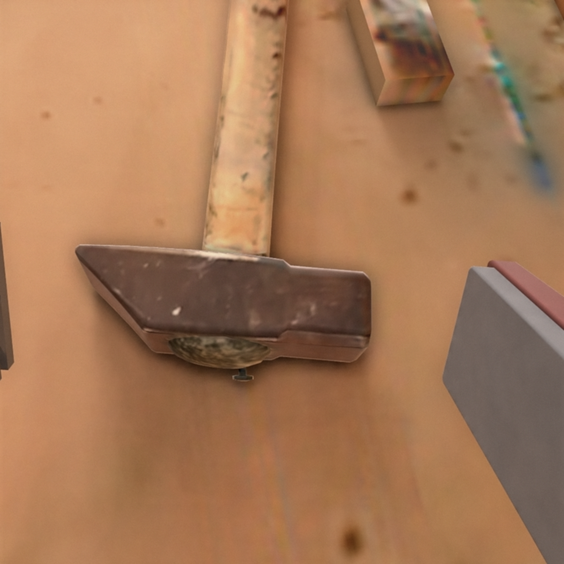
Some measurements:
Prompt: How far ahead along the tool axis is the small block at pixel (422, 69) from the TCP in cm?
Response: 10.5 cm

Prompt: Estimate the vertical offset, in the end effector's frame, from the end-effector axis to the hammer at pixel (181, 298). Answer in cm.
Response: 1.8 cm down

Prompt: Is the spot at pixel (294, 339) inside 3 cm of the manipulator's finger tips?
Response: No

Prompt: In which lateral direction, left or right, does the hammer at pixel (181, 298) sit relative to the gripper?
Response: Left

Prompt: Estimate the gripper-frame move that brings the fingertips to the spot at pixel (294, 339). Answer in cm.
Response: 1.1 cm right / 2.7 cm down / 4.0 cm forward

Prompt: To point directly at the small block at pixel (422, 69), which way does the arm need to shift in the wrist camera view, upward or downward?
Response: Up

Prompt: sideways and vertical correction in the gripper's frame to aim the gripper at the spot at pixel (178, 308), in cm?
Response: 1.5 cm left / 1.9 cm down

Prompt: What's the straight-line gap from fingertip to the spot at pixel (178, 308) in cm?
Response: 4.8 cm

